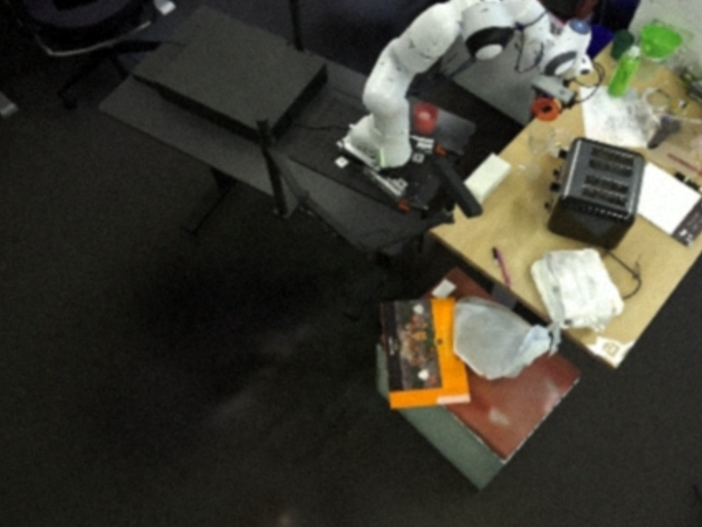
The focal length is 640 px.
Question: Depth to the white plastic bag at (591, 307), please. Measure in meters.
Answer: 1.84 m.

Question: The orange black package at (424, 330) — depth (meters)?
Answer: It's about 2.08 m away.

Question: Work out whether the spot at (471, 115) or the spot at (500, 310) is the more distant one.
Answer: I think the spot at (471, 115).

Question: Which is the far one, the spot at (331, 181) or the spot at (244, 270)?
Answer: Probably the spot at (244, 270).

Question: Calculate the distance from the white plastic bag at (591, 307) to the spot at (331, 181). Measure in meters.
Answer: Just about 0.93 m.

